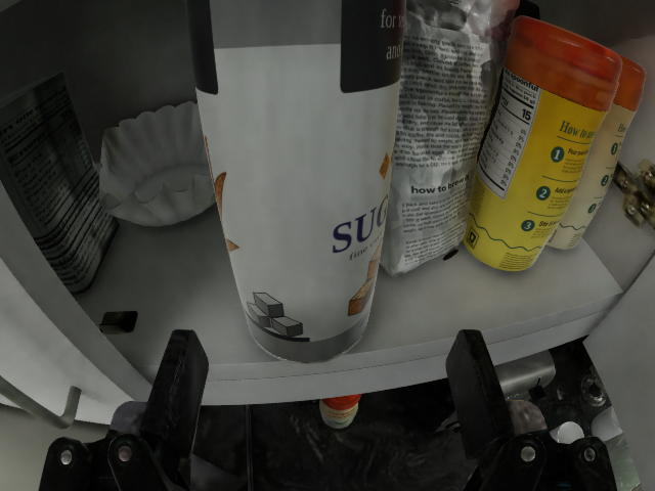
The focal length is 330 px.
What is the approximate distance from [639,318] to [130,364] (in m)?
0.37

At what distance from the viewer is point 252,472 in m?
0.53

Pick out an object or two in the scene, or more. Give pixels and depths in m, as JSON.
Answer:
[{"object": "yellow container", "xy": [532, 120], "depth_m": 0.151}, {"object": "creamer bottle", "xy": [340, 418], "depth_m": 0.553}, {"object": "white canister", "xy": [313, 182], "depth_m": 0.099}]

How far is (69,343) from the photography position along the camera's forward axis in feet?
0.36

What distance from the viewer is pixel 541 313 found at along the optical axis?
0.20 metres

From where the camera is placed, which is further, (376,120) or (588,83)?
(588,83)

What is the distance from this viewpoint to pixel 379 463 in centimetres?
55.1

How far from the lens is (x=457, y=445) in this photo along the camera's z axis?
56.7cm

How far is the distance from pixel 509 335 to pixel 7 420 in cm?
45.2

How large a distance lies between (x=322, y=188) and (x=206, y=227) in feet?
0.62

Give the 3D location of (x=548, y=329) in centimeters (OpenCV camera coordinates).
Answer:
(17.4, 6.7, 21.4)

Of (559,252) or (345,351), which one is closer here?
(345,351)

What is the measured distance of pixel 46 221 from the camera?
161mm

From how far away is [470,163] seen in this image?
18.7 centimetres

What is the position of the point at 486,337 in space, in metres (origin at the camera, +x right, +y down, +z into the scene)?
(0.106, 0.061, 0.196)

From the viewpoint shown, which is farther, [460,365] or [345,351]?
[345,351]

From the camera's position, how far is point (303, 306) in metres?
0.14

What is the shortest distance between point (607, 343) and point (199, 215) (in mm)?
392
